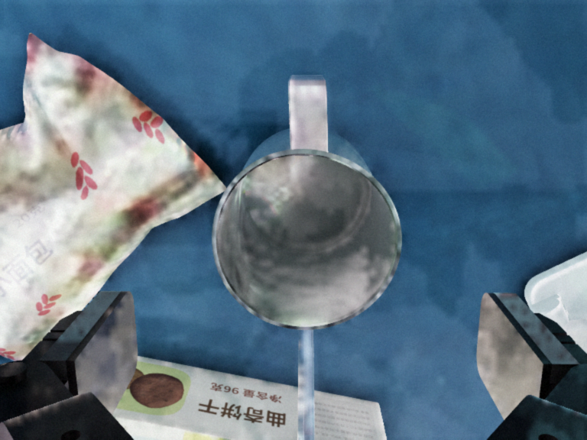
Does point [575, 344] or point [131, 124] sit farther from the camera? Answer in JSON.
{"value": "point [131, 124]"}
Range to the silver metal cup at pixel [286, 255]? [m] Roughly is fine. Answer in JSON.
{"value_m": 0.28}
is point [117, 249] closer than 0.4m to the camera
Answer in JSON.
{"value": true}
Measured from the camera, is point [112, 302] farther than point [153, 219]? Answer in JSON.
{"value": false}
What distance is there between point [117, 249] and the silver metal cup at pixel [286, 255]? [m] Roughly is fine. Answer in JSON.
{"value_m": 0.08}
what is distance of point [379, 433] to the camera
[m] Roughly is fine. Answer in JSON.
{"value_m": 0.29}
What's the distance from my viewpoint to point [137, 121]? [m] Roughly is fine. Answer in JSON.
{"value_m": 0.25}
